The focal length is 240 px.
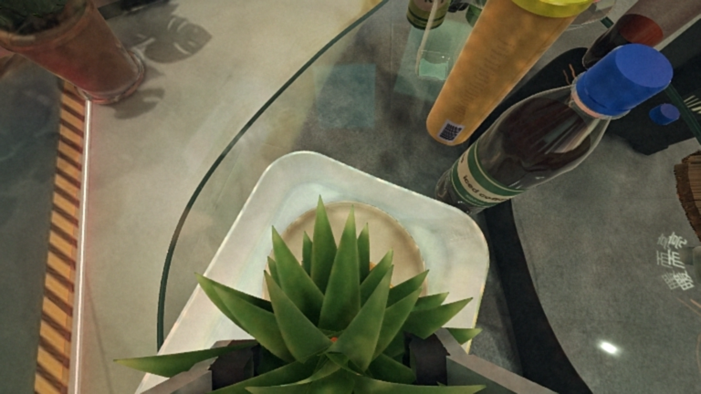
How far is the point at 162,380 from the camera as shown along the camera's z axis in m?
0.228

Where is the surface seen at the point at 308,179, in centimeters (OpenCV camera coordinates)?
(-5.7, -2.4, 33.0)

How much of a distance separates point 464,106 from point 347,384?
0.296m

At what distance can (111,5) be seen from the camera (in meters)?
0.947

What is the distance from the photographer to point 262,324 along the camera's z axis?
67mm

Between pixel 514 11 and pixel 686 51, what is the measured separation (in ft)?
2.671

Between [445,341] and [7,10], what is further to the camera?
[7,10]

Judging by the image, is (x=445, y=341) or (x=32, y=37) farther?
(x=32, y=37)

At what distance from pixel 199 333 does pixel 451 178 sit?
319 millimetres

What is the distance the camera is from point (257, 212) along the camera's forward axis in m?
0.279

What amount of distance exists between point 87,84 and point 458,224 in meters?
1.165

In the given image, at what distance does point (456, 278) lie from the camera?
273 millimetres

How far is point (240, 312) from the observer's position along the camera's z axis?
6.3cm

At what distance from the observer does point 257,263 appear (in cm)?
30.5

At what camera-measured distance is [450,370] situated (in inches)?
2.51

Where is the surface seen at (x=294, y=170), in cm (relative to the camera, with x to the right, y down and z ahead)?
(-7.0, -3.3, 30.0)

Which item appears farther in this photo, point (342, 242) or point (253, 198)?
point (253, 198)
